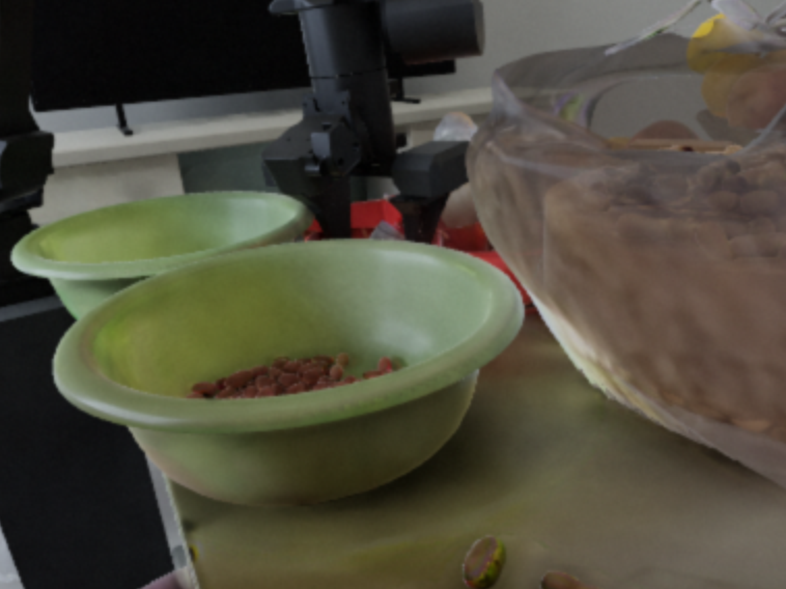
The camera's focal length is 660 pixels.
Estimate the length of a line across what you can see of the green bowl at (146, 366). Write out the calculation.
Actual span ≈ 18.5 cm
Edges: (59, 389), (489, 361)
Apparent span = √((489 − 59)² + (389 − 361)²) = 431 px
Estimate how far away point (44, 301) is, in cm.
62.3
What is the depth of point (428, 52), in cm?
46.2
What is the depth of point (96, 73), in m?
1.680
